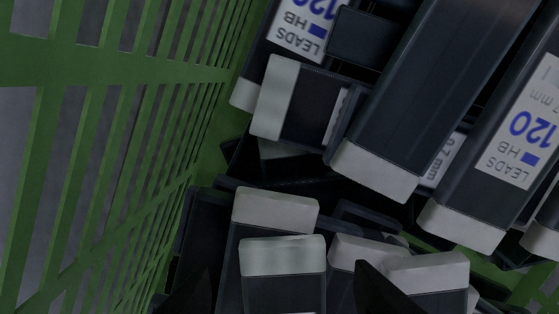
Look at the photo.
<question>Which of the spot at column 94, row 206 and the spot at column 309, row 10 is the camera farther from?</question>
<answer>the spot at column 309, row 10</answer>
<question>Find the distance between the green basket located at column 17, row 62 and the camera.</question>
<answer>~1.6 inches</answer>
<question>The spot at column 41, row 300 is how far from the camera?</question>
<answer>~2.7 inches</answer>
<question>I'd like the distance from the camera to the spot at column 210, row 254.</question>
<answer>~5.2 inches</answer>
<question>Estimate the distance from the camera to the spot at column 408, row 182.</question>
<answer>~4.6 inches</answer>
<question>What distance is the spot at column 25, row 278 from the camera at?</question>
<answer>~7.8 inches</answer>
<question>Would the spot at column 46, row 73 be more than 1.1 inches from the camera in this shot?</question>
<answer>yes</answer>
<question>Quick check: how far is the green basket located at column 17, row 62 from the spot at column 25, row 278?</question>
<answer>~8.7 inches</answer>
